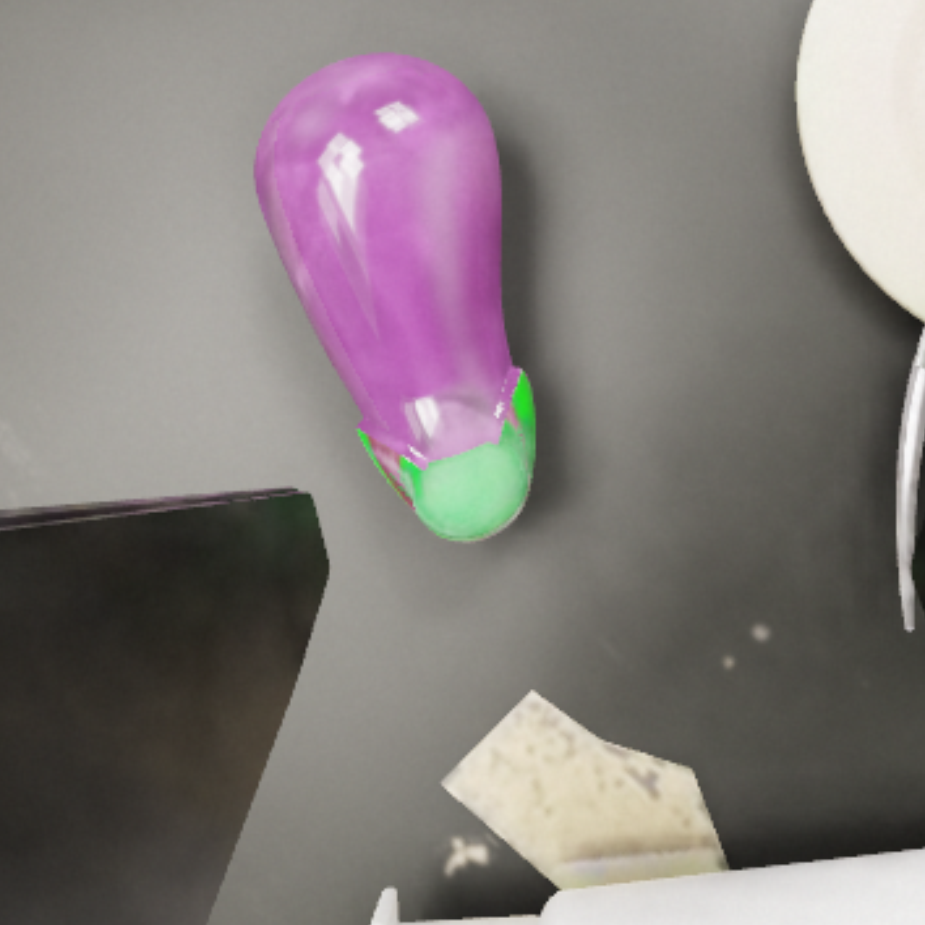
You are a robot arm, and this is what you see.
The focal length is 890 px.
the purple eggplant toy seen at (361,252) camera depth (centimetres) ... 13
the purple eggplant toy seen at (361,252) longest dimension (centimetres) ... 7
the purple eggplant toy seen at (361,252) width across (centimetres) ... 3
